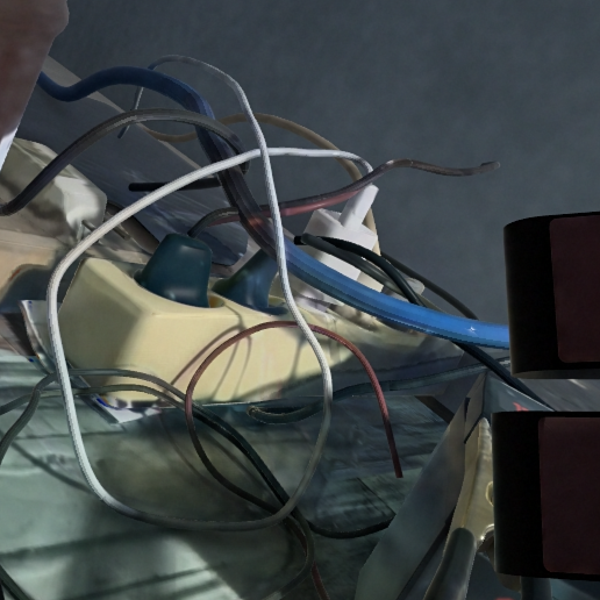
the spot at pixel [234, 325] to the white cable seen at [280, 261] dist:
4.2 centimetres.
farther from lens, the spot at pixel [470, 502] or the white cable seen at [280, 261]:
The white cable seen at [280, 261].
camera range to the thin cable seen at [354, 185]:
35.9 centimetres.
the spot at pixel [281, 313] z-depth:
37.7 centimetres.
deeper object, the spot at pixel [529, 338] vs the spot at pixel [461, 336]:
The spot at pixel [461, 336].
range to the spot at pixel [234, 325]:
35.1 centimetres.
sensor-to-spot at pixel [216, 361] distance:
35.6 centimetres.
